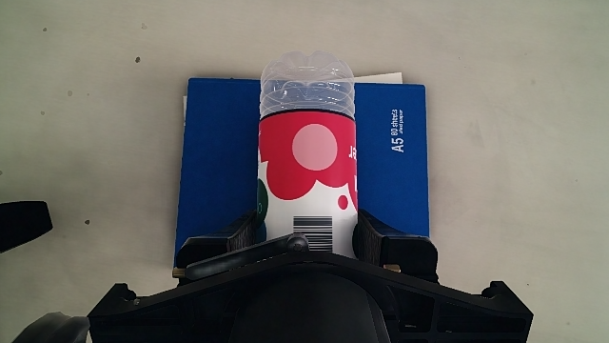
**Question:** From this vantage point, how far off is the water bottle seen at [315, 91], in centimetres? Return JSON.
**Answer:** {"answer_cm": 17.5}

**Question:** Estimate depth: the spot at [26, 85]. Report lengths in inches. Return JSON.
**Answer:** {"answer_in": 10.1}

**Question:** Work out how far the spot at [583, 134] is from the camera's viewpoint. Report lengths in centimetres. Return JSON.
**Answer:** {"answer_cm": 26.0}

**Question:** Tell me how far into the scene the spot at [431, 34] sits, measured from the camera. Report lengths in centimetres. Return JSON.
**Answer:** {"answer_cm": 26.5}

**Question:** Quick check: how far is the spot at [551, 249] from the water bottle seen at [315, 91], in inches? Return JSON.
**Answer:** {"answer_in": 9.2}

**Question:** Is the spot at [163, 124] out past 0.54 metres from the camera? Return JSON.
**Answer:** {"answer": false}

